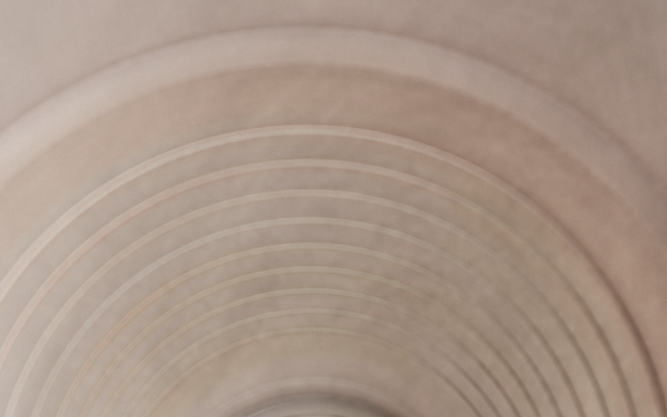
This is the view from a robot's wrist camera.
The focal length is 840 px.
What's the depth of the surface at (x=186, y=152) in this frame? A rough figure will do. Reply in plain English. The surface at (x=186, y=152) has a depth from the camera of 10 cm.
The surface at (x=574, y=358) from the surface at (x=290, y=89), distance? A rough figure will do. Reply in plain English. The surface at (x=290, y=89) lies at a distance from the surface at (x=574, y=358) of about 5 cm.
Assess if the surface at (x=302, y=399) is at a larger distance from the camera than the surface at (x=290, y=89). yep
